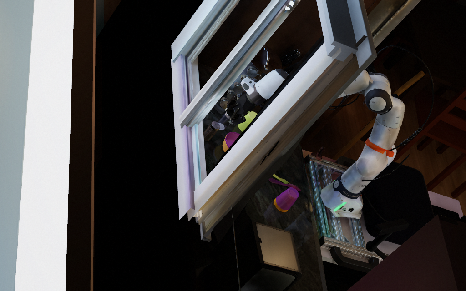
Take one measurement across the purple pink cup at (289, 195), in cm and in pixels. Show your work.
Physical size: about 10.4 cm
Edges: (279, 206), (296, 189)
Size in pixels = sqrt((296 - 279)^2 + (206 - 189)^2) = 24 px
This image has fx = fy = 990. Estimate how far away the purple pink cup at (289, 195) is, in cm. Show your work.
Depth = focal length * physical size / size in pixels = 990 * 10.4 / 24 = 429.0 cm
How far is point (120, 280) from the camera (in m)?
4.451
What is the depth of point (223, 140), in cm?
440.2
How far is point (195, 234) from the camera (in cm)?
396.6
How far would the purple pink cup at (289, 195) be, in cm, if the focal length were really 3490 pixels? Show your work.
Depth = focal length * physical size / size in pixels = 3490 * 10.4 / 24 = 1512.3 cm
